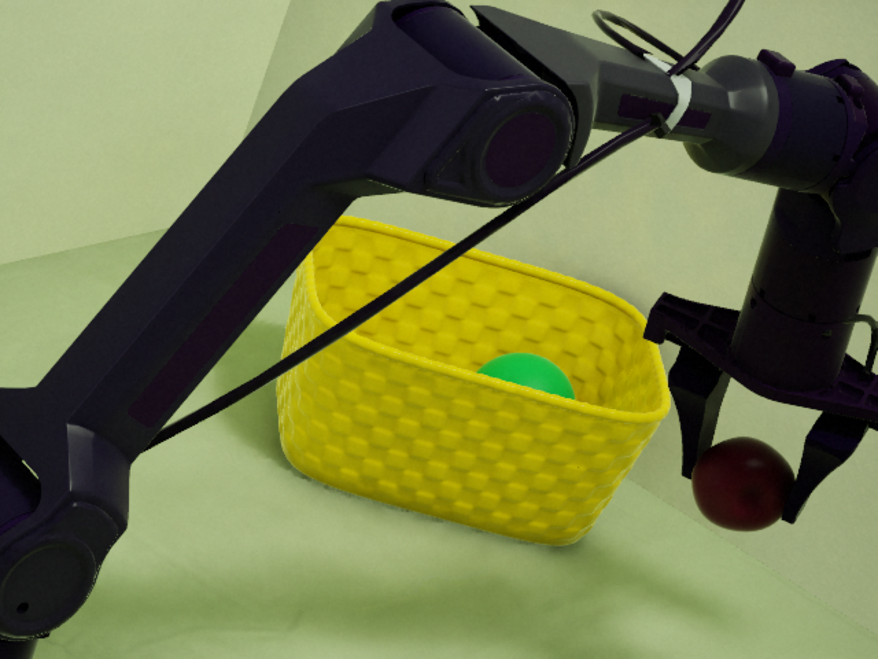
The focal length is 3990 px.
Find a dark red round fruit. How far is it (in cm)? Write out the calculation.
Position in the image: (763, 481)
Edge pixels: (723, 528), (758, 439)
Size in the image = sqrt((758 - 723)**2 + (528 - 439)**2) = 96 px
Physical size ~ 5.0 cm
Distance from the camera = focal length * physical size / size in the image = 3990 * 5.0 / 96 = 207.8 cm
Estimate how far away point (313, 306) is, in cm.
223.1
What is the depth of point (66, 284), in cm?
240.4
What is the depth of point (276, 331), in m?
2.443
